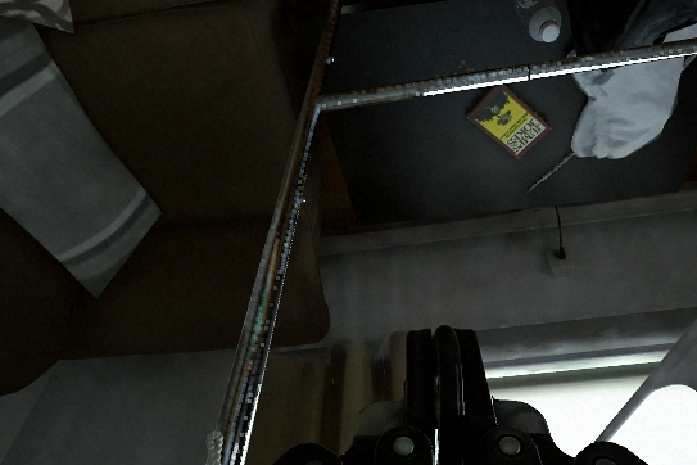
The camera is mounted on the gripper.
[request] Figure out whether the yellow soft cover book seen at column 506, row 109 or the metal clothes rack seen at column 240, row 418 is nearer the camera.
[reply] the metal clothes rack
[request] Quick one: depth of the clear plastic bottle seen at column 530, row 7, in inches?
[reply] 33.2 in
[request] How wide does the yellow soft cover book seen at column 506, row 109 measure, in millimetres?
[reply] 107 mm
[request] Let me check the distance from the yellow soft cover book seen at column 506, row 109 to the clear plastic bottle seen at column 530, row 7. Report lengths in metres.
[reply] 0.274 m
